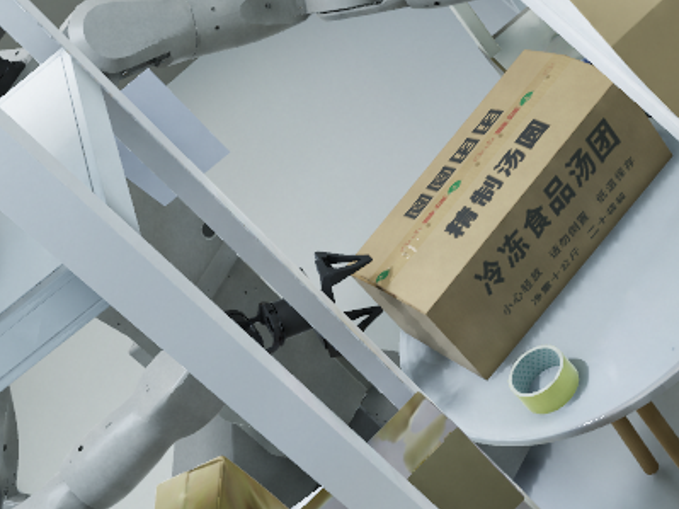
How much distance separates the camera from the brown cardboard box at (576,186)? I need it in metres. Format: JSON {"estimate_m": 2.12}
Tell me the distance from the camera to point (591,365). I need it in metres. Format: JSON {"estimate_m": 2.03}
Is point (414,303) more distant from the camera than 0.9m? Format: JSON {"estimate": true}
Tell me by how much point (538,211) is farther from the camera than point (104,155). I need it in metres. Format: JSON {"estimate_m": 0.80}
How big is the depth gap between point (657,239) and point (114,171)? I need it in metres. Format: JSON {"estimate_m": 0.81}
